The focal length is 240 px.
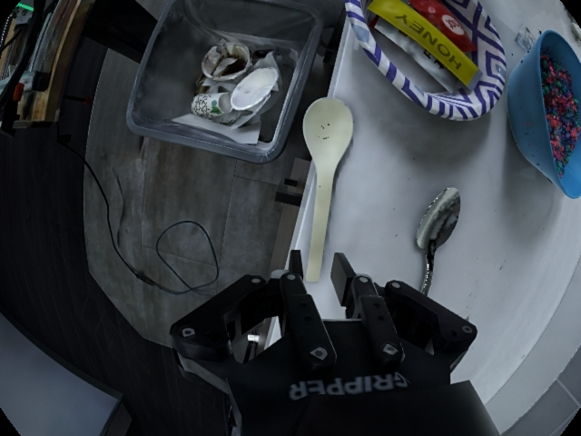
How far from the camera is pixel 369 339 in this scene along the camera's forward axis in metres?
0.077

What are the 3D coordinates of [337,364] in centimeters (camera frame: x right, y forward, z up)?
(1.6, 7.0, -5.0)

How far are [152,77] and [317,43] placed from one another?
40.2 cm

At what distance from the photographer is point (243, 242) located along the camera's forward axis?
1.114 metres

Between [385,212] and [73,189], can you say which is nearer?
[385,212]

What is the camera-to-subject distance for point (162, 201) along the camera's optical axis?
1.055 metres

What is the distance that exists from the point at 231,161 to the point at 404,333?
3.312 ft

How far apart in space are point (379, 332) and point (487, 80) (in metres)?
0.212

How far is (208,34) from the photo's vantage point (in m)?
0.544

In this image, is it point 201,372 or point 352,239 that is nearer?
point 201,372

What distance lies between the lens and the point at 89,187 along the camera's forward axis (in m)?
1.023

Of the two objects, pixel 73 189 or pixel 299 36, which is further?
pixel 73 189

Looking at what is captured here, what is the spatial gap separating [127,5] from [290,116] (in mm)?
561

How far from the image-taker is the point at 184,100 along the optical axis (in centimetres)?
63.5

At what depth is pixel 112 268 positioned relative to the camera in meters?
1.157

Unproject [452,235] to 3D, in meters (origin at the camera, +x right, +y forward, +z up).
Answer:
(0.157, 0.194, -0.017)

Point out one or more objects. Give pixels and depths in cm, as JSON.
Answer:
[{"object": "paper sheet", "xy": [250, 131], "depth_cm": 58.7}, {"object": "blue bowl", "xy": [535, 101], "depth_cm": 10.5}, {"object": "yellow packet", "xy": [419, 24], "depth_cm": 11.9}, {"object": "metal spoon", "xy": [446, 222], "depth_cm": 18.3}, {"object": "small red packet", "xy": [448, 23], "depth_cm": 11.8}]

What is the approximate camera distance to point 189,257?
44.66 inches
